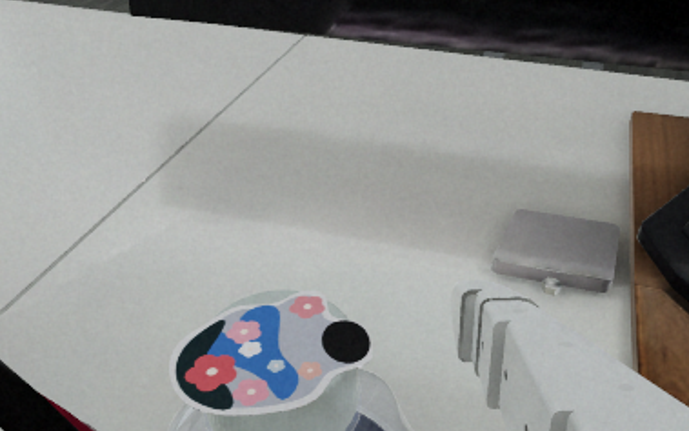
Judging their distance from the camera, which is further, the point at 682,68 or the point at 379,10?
the point at 379,10

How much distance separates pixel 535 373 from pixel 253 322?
0.061 metres

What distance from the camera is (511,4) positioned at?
247 millimetres

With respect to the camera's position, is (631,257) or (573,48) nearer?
(573,48)

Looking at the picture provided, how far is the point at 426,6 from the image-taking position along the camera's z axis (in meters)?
0.256

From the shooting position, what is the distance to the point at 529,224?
32.9 centimetres

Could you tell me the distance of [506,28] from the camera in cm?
25.1

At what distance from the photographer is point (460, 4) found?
9.94 inches

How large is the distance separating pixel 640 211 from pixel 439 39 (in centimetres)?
16.0

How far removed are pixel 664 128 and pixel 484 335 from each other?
15.23 inches

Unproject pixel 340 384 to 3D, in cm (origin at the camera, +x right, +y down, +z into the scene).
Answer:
(-0.1, 2.9, 10.6)

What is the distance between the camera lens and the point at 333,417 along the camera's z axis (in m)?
0.110

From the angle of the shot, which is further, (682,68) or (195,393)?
(682,68)

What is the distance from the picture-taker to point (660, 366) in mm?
249

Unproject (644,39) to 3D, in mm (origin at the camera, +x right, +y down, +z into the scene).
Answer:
(112, -65, 238)

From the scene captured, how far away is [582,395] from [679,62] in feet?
0.701

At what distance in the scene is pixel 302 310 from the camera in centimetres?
11.9
